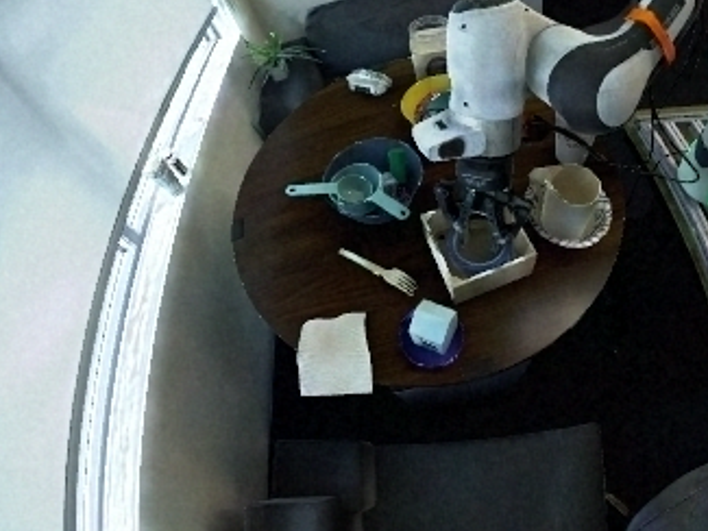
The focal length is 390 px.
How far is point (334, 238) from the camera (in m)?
0.693
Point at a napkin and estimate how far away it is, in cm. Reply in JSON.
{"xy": [319, 357], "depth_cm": 59.1}
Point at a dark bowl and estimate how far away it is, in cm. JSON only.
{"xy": [377, 157], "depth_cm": 71.1}
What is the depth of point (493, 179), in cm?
44.7
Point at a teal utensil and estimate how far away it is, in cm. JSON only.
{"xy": [386, 201], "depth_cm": 60.7}
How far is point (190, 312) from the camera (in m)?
1.124
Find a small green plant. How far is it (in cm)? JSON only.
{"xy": [277, 70], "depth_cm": 176.2}
